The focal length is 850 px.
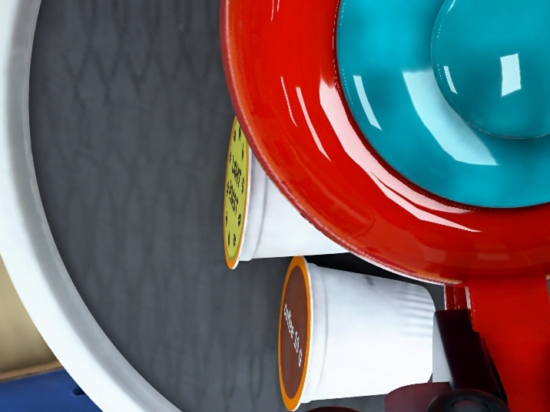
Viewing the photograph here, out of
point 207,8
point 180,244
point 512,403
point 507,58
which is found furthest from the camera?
point 180,244

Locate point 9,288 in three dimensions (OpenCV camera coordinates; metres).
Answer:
(-0.153, 0.048, 0.500)

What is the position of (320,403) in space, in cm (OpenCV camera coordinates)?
(1.7, 7.2, 31.2)

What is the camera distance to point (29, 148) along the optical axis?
28.6cm

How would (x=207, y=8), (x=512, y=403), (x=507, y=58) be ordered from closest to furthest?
(x=507, y=58)
(x=512, y=403)
(x=207, y=8)

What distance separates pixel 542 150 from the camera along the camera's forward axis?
0.451 feet

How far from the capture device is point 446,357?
14.4 centimetres

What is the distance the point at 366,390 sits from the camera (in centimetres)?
27.0

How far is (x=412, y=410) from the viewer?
13.1 centimetres

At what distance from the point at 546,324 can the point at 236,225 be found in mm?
123

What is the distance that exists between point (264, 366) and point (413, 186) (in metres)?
0.18

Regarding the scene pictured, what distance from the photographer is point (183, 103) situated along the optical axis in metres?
0.28

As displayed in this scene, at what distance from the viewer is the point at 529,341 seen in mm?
149

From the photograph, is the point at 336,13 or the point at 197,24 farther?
the point at 197,24

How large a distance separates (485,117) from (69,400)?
38.0 centimetres

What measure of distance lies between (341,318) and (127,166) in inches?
3.50

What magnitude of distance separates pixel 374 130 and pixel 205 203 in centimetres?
15.7

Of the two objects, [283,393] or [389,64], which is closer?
[389,64]

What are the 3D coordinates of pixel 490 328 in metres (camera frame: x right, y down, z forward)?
(0.039, 0.022, 0.151)

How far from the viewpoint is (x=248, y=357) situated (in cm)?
30.8

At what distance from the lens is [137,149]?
0.29 metres

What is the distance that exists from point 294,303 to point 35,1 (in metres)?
0.12
